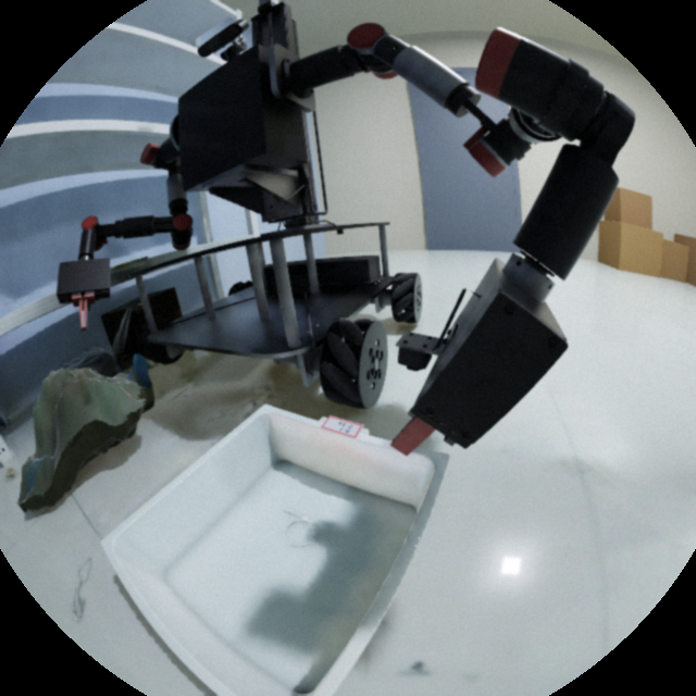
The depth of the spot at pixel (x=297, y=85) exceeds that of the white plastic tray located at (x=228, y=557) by 156 millimetres.
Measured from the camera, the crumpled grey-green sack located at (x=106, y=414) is 330 millimetres away.
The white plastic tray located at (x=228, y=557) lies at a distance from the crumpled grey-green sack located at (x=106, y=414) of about 314 millimetres.
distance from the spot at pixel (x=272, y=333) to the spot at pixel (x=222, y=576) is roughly 397 millimetres
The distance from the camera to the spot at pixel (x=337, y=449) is 317 millimetres.
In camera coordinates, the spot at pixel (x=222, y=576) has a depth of 207 millimetres.
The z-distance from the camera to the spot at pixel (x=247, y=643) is 139 millimetres.
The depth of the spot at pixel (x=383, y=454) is 284 millimetres.
